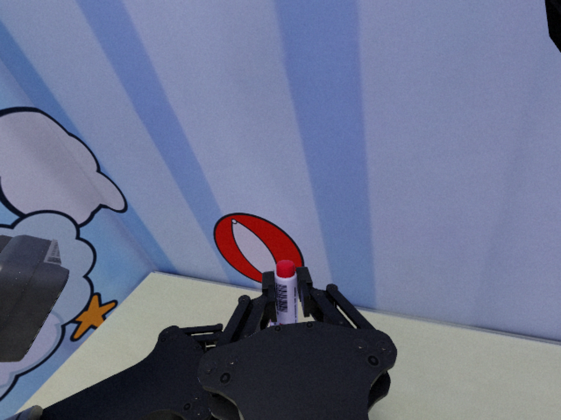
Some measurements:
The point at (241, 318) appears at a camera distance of 13.0 centimeters.
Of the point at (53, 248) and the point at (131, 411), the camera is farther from the point at (131, 411).
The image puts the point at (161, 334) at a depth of 20.2 centimeters.
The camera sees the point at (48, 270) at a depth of 9.5 centimeters.
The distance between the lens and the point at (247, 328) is 12.3 centimeters.
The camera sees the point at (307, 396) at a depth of 8.9 centimeters.
